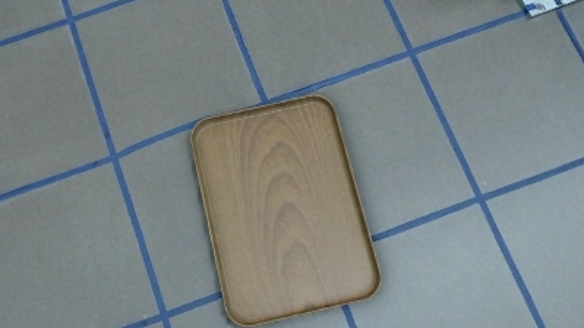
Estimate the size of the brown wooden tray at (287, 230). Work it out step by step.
Real size ≈ 30.5 cm
Edge pixels: (262, 105), (307, 313)
Size in the image = √((307 − 262)² + (313 − 105)²) = 213 px
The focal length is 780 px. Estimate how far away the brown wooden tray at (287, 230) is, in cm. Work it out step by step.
Depth = focal length × real size / size in the image = 780 × 30.5 / 213 = 111.7 cm
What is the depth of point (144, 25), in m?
1.234
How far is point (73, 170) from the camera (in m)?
1.158
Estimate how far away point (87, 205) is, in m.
1.139
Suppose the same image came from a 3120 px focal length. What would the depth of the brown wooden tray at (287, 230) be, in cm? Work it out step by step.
Depth = focal length × real size / size in the image = 3120 × 30.5 / 213 = 446.8 cm
